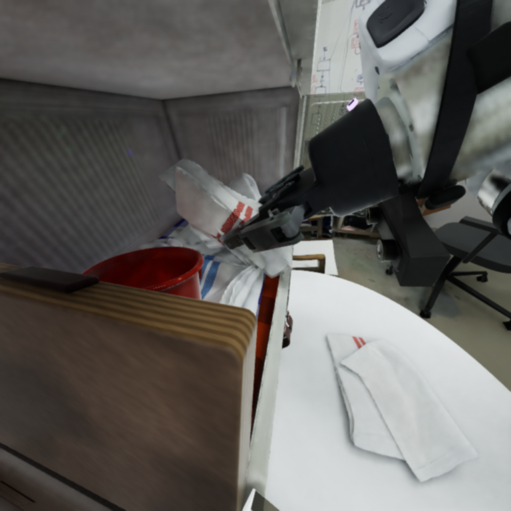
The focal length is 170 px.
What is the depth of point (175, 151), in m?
0.384
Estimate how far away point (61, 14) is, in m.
0.079
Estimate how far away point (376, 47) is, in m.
0.106
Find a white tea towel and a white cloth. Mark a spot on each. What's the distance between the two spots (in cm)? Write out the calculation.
White tea towel: pixel (203, 197), depth: about 17.7 cm
White cloth: pixel (404, 407), depth: about 33.8 cm
Offset in the image plane: about 51.8 cm
Depth offset = 33.8 - 17.7 = 16.1 cm
Distance = sqrt(offset in the image plane^2 + depth offset^2) = sqrt(51.8^2 + 16.1^2) = 54.2 cm
